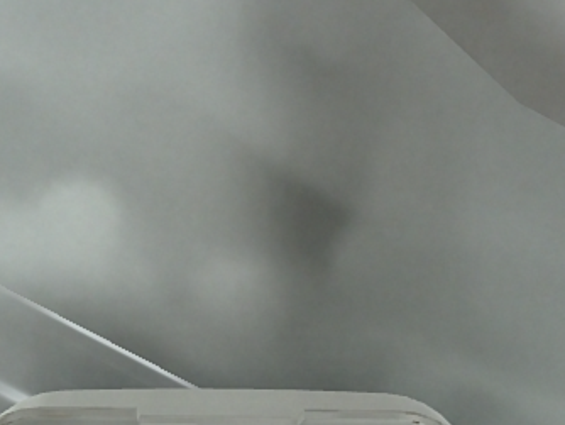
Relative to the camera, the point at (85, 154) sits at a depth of 111 millimetres.
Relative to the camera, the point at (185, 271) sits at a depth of 111 millimetres.
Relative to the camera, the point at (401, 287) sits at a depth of 112 millimetres.
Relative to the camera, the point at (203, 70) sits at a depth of 111 millimetres.
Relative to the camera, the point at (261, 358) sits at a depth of 112 millimetres.
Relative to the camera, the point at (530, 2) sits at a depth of 167 millimetres.
